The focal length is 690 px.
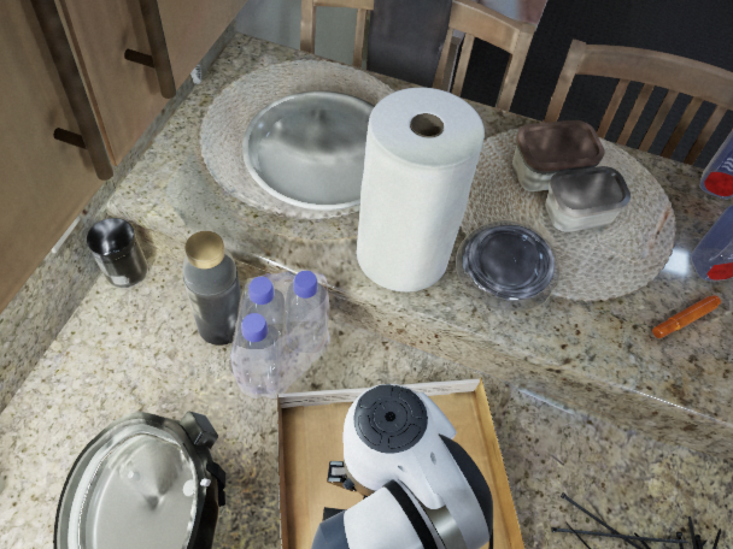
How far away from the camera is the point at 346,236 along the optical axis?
3.682 ft

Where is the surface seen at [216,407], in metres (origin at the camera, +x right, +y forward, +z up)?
(-0.234, 1.067, -0.207)

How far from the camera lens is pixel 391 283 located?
41.51 inches

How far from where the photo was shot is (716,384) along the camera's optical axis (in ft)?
3.337

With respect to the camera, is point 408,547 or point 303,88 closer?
point 408,547

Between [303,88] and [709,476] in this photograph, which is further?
[303,88]

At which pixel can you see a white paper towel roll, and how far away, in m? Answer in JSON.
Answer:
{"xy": [397, 188], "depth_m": 0.881}

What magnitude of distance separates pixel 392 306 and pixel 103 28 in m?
0.657

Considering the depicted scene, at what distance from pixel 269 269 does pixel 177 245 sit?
0.184 meters

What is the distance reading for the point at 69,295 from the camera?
1112 millimetres

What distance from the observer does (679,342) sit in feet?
3.454

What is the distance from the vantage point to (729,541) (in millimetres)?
1008

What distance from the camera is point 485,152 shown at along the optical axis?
124.0cm

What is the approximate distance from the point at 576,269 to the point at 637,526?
394 millimetres

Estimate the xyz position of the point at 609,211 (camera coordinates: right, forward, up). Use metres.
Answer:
(0.386, 1.106, 0.101)

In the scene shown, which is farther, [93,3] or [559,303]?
[559,303]

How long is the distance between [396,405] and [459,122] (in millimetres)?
406

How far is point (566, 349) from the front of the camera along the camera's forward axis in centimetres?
103.3
